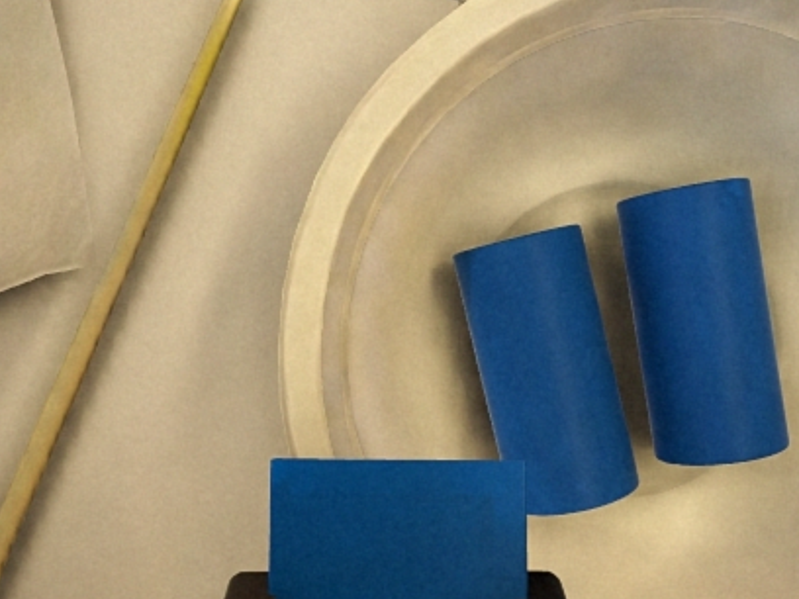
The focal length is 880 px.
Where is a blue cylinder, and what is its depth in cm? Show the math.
Pixel: (725, 323)
Opposite edges: (682, 186), (724, 463)
Apparent size = sqrt((724 - 682)^2 + (463 - 186)^2) = 280 px
Actual size: about 6.0 cm
Depth = focal length * actual size / apparent size = 880 * 6.0 / 280 = 18.9 cm
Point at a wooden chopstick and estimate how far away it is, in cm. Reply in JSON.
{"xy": [116, 271], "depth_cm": 21.5}
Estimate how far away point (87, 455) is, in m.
0.222
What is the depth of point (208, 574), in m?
0.224
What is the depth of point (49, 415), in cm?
21.7
